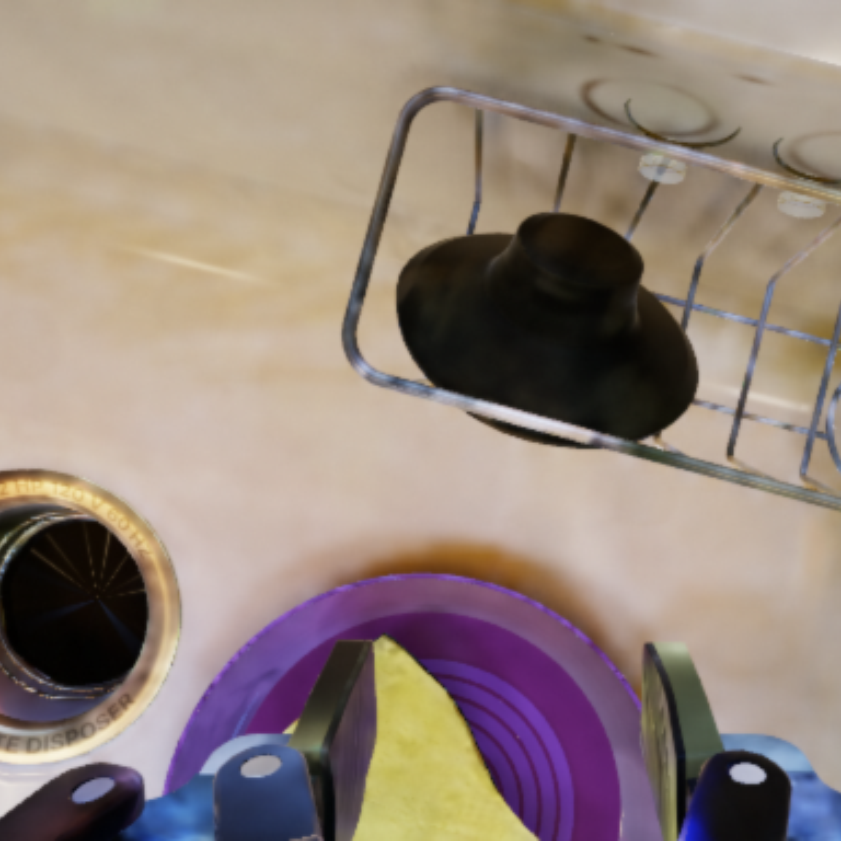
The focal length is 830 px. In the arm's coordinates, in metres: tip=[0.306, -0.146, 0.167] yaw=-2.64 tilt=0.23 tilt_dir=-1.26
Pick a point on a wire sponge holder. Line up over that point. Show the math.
Wire sponge holder: pixel (555, 119)
Spot straight below the gripper: (505, 565)
Offset right in the picture ≈ 0.010 m
Offset up in the picture ≈ 0.120 m
Picture right, in the arm's axes = (cos(yaw), sin(yaw)) = (cos(-2.64), sin(-2.64)) = (-0.877, -0.481)
Picture up, in the arm's axes = (-sin(yaw), cos(yaw)) = (0.481, -0.877)
Move = offset right × picture right + offset up × picture up = 0.010 × (-0.877, -0.481) + 0.120 × (0.481, -0.877) = (0.049, -0.110) m
New position = tip + move = (0.306, -0.146) + (0.049, -0.110) = (0.355, -0.256) m
Length of the move = √(0.049² + (-0.110)²) = 0.120 m
Lined up before moving (within 0.02 m)? 0.120 ≥ 0.02, so no
